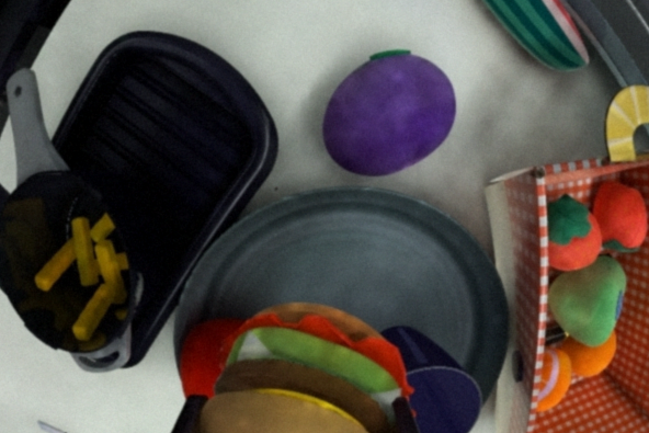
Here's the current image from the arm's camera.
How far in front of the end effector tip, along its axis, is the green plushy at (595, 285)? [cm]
About 9.2 cm
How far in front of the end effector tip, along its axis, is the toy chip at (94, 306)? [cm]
About 9.6 cm
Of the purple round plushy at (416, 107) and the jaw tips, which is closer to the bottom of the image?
The jaw tips
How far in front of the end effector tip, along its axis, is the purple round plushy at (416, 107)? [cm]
About 8.0 cm
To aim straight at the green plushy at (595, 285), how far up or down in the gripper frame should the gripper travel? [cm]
Up: 1.0 cm
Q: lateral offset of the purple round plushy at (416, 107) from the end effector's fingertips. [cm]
Right: 5.9 cm
